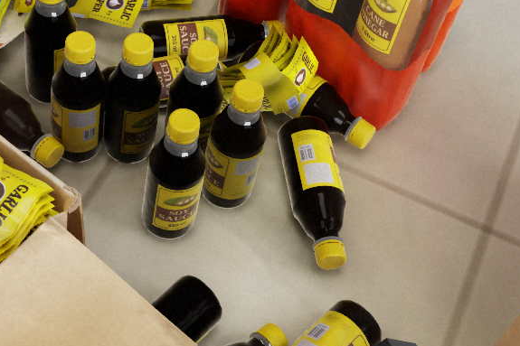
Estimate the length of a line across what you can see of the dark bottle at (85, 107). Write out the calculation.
Actual span ≈ 5.8 cm
Edge pixels: (50, 107), (104, 107)
Span in the image = 104 - 50 = 54 px
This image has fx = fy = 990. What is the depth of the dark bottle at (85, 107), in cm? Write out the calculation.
Depth = focal length * actual span / span in the image = 990 * 5.8 / 54 = 106.3 cm
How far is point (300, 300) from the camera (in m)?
1.019
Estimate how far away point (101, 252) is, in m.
1.038
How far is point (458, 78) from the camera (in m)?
1.235
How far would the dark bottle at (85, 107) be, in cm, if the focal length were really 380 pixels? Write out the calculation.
Depth = focal length * actual span / span in the image = 380 * 5.8 / 54 = 40.8 cm
